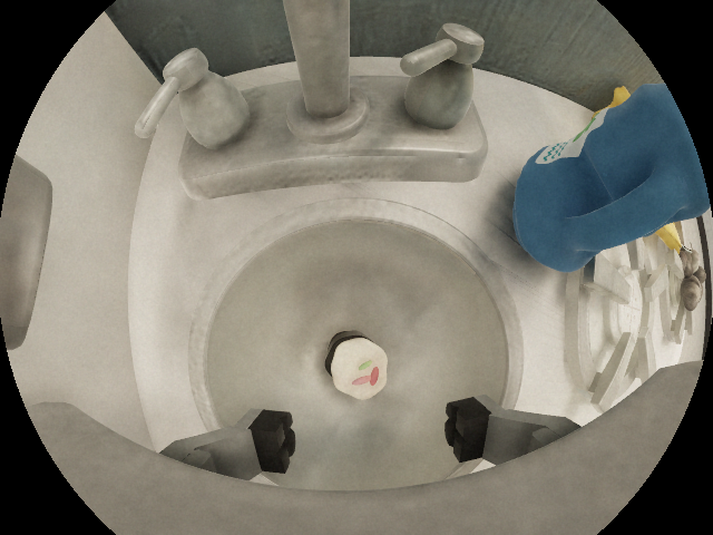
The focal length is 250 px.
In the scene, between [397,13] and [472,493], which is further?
[397,13]

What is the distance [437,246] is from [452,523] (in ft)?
0.324

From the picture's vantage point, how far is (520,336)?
96 mm

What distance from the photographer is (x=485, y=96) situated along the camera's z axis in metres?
0.115

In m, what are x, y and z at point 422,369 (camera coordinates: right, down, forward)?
(0.042, 0.064, 0.143)

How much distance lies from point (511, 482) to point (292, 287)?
12.6 cm

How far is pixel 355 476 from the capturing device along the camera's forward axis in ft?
0.343

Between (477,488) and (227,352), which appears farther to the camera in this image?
(227,352)

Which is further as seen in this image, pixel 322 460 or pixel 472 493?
pixel 322 460

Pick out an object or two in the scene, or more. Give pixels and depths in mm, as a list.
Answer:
- blue detergent bottle (587, 200): 59 mm
- tap handle (212, 112): 70 mm

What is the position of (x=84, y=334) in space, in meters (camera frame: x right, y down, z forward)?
(-0.126, 0.031, 0.061)

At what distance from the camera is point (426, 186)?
105 mm

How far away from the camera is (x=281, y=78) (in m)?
0.114

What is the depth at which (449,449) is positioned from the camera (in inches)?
3.98

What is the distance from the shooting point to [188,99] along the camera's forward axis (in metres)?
0.062

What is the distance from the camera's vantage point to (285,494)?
2.7 centimetres

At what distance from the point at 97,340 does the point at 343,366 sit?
0.433 feet

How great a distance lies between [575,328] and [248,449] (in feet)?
0.496
